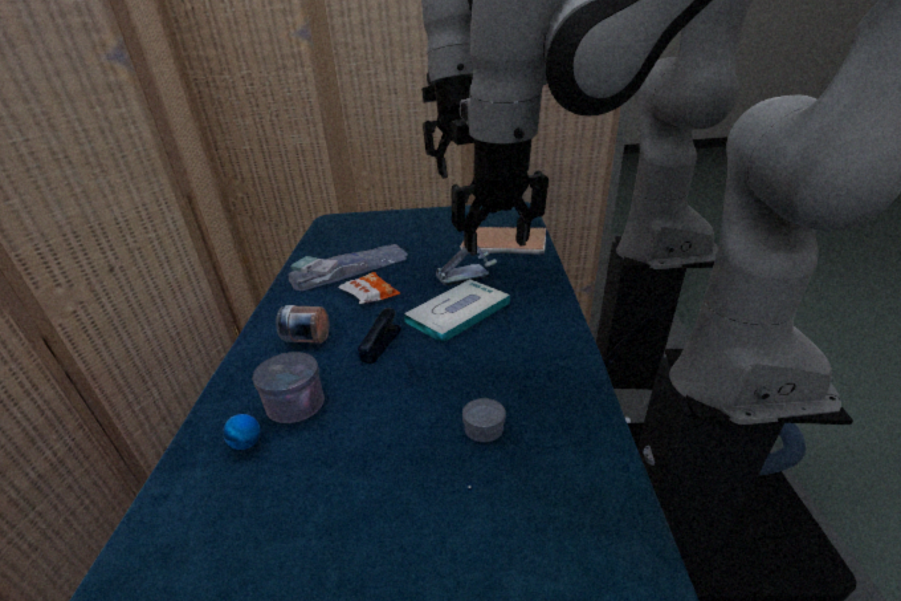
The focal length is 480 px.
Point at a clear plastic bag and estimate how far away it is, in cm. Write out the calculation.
Location: (379, 258)
Edges: (290, 282), (401, 248)
Size in pixels = √((401 − 290)² + (282 − 248)²) = 116 px
True size ≈ 30.3 cm
Depth = focal length × true size ÷ size in pixels = 480 × 30.3 ÷ 116 = 125.4 cm
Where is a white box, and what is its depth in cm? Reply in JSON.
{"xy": [424, 317], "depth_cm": 94.7}
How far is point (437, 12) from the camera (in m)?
0.821
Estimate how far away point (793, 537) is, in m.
1.184
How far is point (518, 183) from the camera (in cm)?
66.9
